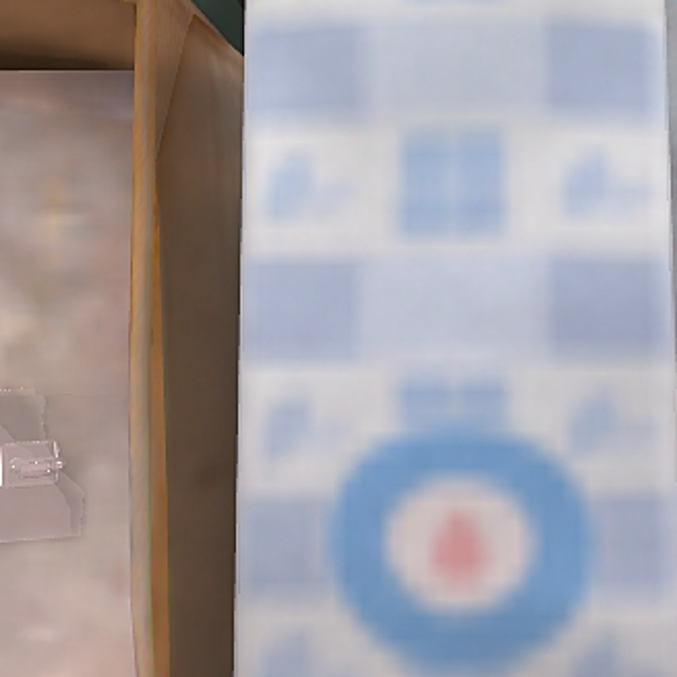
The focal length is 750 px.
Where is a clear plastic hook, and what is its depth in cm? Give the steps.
Location: (32, 506)
Opposite edges: (20, 389), (27, 540)
Apparent size = √((27 - 20)² + (540 - 389)²) = 151 px
Real size ≈ 5.8 cm
Distance = focal length × real size / apparent size = 750 × 5.8 / 151 = 28.8 cm
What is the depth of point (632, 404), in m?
0.145
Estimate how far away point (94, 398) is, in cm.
29.0
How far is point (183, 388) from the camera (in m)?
0.215
